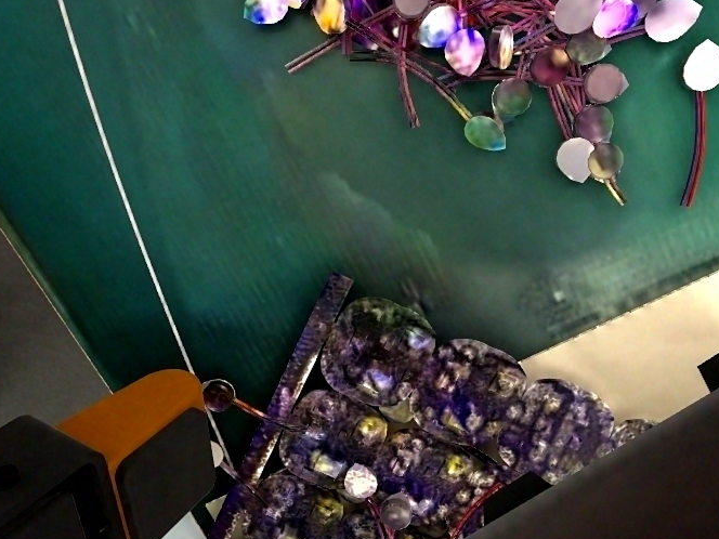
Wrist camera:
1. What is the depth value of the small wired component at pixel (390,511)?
139 millimetres
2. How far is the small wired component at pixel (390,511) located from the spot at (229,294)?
66 millimetres
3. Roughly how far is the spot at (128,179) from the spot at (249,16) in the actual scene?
46 millimetres
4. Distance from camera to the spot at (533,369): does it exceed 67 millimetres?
yes
